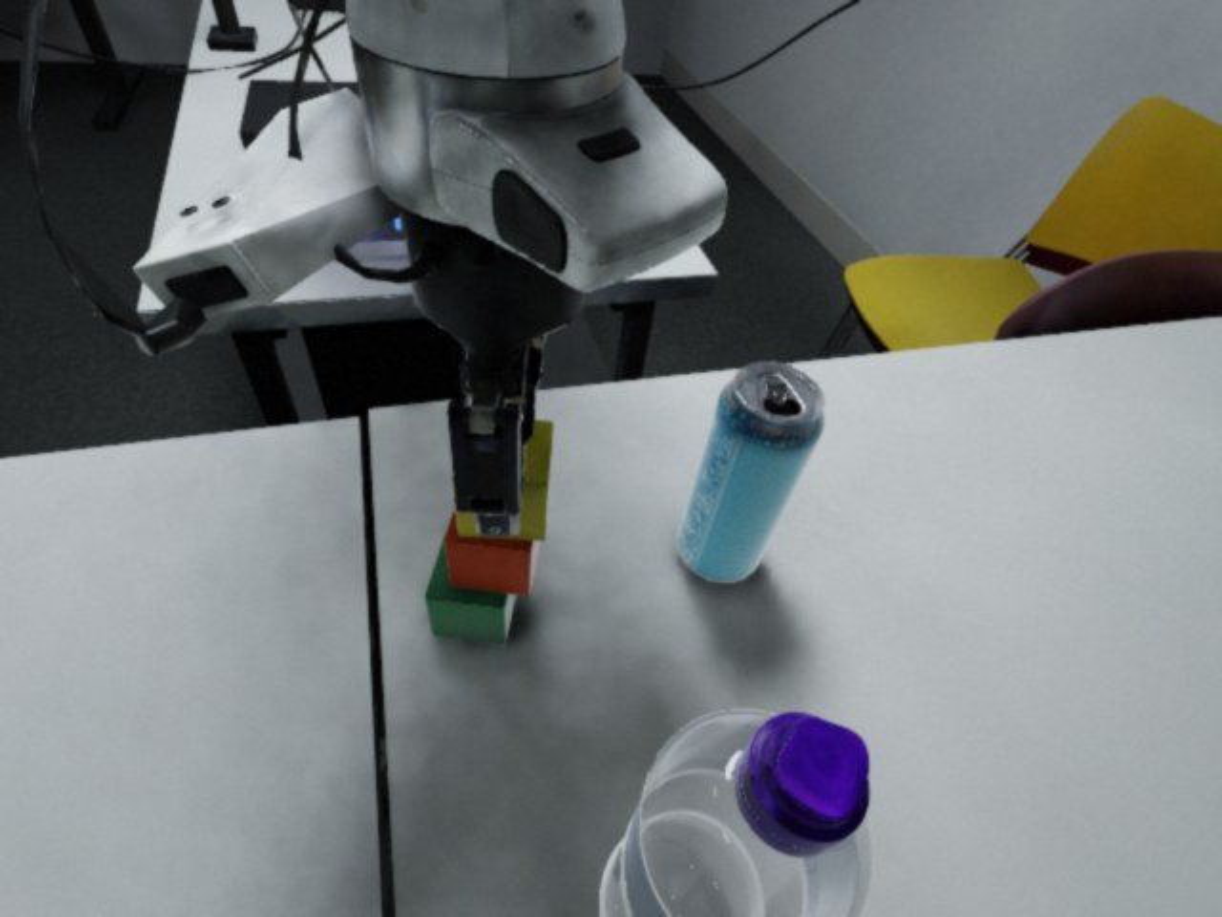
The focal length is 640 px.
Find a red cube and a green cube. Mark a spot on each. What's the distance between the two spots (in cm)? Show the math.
Red cube: pixel (489, 558), depth ≈ 37.3 cm
Green cube: pixel (461, 612), depth ≈ 40.1 cm
Difference in the image plane ≈ 4.5 cm
Depth difference = 40.1 - 37.3 = 2.8 cm
Distance = √(difference in the image plane² + depth difference²) = √(4.5² + 2.8²) = 5.3 cm
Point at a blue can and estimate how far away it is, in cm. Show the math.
Pixel: (724, 533)
Edge pixels: (702, 450), (792, 492)
Size in the image = √((792 - 702)² + (492 - 450)²) = 99 px
Real size ≈ 6.3 cm
Distance = focal length × real size / size in the image = 640 × 6.3 / 99 = 40.7 cm
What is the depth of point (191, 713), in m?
0.381
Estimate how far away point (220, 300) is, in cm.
19.9
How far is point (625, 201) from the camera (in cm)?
18.6
